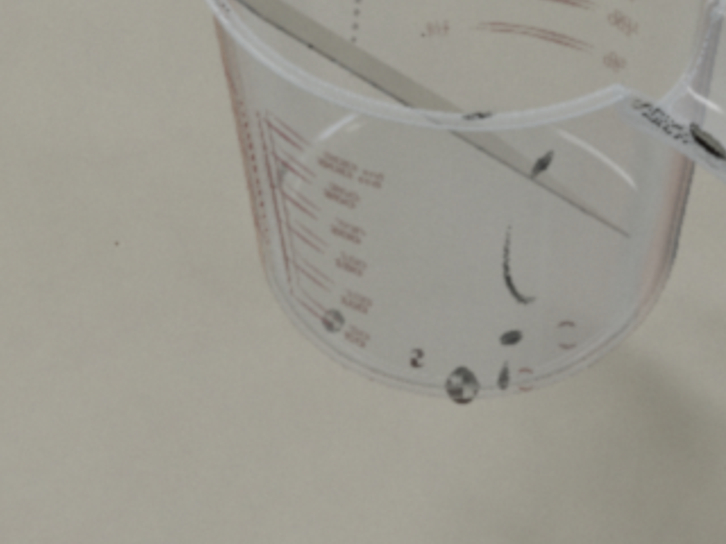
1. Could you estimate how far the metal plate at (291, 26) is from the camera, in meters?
0.981 m
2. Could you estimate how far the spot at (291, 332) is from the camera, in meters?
1.119 m
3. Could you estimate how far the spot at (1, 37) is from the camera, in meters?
1.167 m
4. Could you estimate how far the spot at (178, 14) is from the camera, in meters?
1.170 m
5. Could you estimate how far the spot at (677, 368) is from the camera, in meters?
1.112 m
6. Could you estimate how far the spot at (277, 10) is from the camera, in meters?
1.000 m
